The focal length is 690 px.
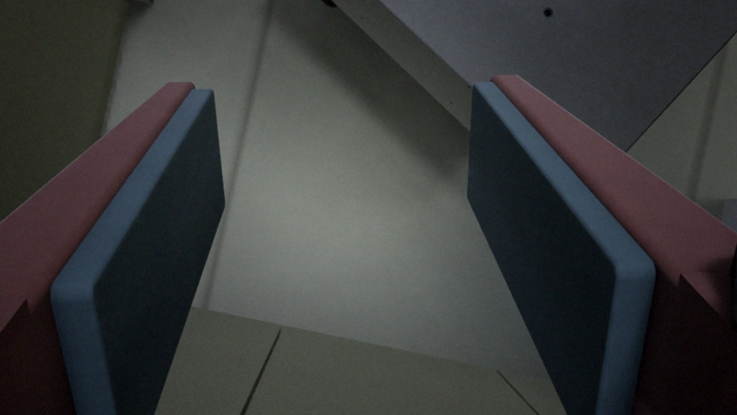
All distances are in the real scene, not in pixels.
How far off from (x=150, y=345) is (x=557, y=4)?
848 millimetres

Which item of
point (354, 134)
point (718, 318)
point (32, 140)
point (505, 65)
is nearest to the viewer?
point (718, 318)

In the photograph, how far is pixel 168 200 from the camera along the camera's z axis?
0.075m

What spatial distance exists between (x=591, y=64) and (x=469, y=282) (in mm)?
499

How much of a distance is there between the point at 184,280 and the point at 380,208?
1.134m

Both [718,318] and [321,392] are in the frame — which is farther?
[321,392]

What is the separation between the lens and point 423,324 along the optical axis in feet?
4.001

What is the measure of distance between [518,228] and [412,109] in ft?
3.770

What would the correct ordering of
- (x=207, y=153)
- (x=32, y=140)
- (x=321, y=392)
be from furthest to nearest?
(x=32, y=140), (x=321, y=392), (x=207, y=153)

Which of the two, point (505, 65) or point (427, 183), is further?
point (427, 183)

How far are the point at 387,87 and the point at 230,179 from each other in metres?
0.317

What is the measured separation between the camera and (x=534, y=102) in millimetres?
92

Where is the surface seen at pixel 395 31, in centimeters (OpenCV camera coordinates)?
(3.4, -22.4, 88.8)

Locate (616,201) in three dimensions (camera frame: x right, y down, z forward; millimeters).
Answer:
(22, -1, 62)

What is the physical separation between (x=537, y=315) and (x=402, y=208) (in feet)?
3.748

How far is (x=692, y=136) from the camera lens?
123.8 centimetres

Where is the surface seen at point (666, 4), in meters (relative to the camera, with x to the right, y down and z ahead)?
(0.361, -0.246, 0.841)

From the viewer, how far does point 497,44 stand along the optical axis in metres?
0.832

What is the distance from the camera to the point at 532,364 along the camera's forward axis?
48.35 inches

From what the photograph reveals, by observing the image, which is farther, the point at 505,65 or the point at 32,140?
the point at 32,140

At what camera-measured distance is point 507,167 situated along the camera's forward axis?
0.086 meters

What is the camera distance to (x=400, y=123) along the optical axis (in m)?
1.215

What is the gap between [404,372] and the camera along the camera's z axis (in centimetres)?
96.9
